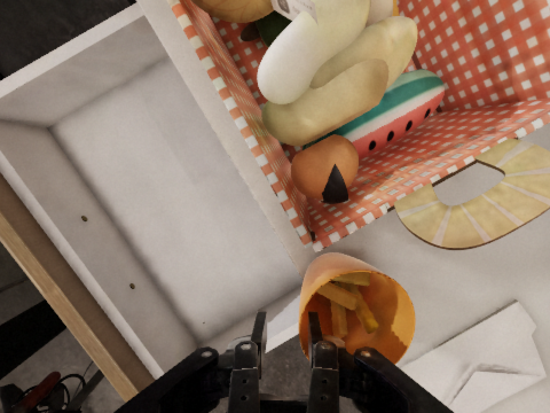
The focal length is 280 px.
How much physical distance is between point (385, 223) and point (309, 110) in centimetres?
14.7

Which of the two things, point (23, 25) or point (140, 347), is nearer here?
point (140, 347)

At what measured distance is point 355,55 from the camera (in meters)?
0.135

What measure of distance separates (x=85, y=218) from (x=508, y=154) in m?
0.418

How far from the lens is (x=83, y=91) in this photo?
1.171 feet

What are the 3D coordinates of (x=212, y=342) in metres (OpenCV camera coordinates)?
(-0.089, 0.198, 0.414)

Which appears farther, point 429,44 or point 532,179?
point 429,44

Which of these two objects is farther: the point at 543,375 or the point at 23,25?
the point at 23,25

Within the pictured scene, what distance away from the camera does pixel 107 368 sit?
0.997 ft

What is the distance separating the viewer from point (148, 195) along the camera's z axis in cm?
40.5

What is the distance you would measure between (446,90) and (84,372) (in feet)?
5.068

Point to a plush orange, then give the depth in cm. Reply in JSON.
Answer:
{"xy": [322, 158], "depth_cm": 16.3}

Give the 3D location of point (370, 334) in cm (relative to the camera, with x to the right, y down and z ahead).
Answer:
(7.5, 9.9, 21.3)

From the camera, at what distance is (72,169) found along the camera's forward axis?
1.294 feet

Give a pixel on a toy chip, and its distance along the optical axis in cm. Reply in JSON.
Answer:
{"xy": [342, 294], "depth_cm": 22.1}

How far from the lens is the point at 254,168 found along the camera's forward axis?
0.244m

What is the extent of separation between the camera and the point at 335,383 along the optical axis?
11.2cm

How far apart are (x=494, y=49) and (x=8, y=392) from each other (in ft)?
3.065

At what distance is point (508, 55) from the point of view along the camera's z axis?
166 mm
